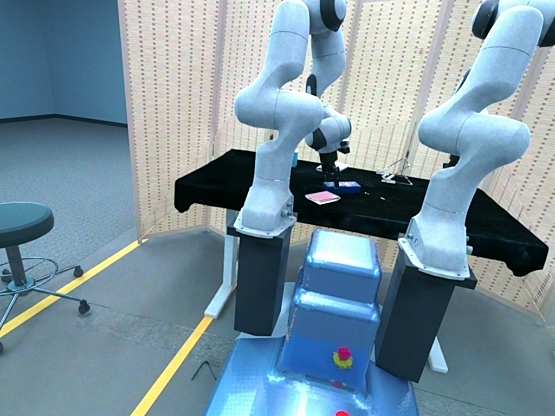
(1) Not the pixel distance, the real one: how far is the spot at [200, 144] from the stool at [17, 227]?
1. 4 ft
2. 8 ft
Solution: 1
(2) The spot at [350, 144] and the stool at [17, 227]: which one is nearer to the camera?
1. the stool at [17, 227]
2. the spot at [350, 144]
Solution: 1
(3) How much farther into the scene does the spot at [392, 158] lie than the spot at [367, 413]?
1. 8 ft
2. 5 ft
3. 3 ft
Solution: 3
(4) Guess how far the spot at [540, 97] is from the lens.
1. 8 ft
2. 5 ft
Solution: 2
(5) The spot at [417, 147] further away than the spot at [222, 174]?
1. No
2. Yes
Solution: 2
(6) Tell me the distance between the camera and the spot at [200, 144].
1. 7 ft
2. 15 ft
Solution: 1
